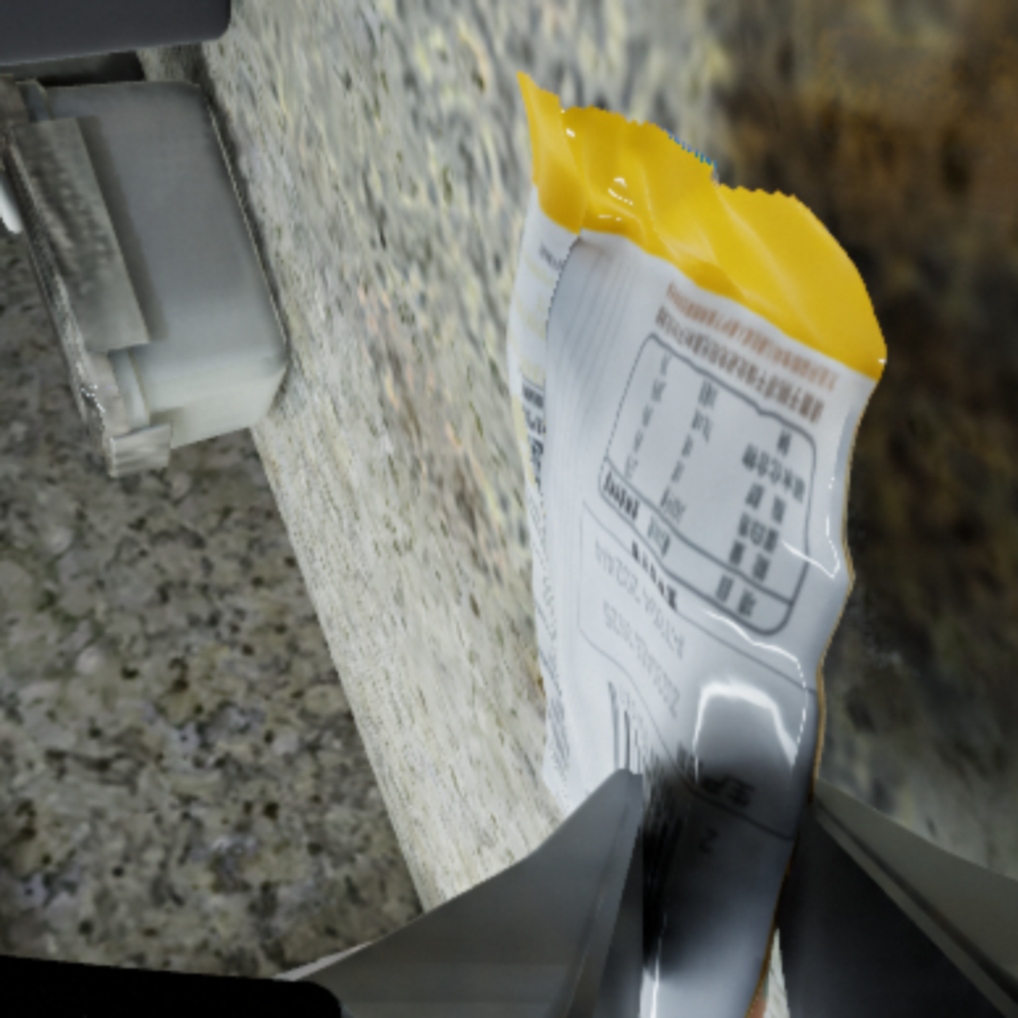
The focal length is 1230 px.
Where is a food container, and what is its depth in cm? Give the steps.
Pixel: (190, 282)
Endpoints: (80, 86), (198, 440)
Size in the image = sqrt((198 - 80)^2 + (440 - 86)^2) = 373 px
Real size: about 12.9 cm
Distance from the camera = focal length * real size / size in the image = 1230 * 12.9 / 373 = 42.5 cm
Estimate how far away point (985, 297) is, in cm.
12.0
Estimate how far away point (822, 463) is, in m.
0.087
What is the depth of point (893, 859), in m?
0.077
